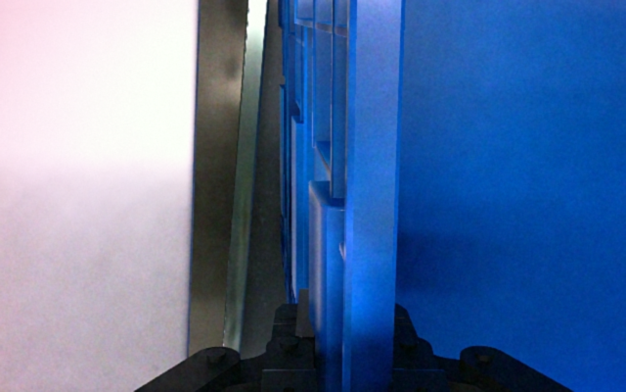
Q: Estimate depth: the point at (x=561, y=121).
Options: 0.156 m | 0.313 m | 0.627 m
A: 0.313 m
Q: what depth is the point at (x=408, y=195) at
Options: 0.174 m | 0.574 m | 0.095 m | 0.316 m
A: 0.316 m
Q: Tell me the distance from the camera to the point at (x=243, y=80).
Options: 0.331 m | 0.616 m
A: 0.616 m
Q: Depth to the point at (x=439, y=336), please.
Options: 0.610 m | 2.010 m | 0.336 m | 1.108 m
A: 0.336 m
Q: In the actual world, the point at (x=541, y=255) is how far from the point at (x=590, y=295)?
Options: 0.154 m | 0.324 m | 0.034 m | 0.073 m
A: 0.034 m
